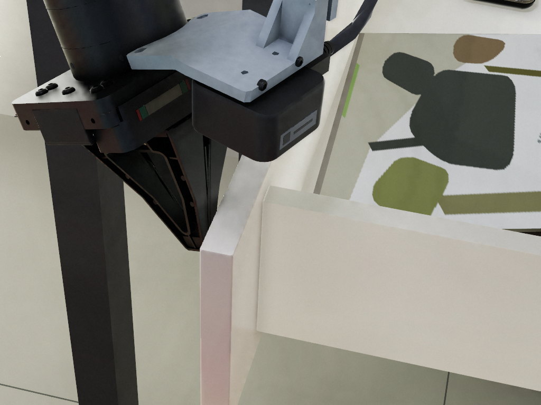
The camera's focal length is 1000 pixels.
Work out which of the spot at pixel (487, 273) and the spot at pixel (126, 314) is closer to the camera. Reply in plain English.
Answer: The spot at pixel (487, 273) is closer.
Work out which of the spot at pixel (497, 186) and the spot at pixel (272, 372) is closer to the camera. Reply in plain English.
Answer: The spot at pixel (497, 186) is closer.
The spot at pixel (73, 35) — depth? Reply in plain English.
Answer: Close to 42.8 cm.
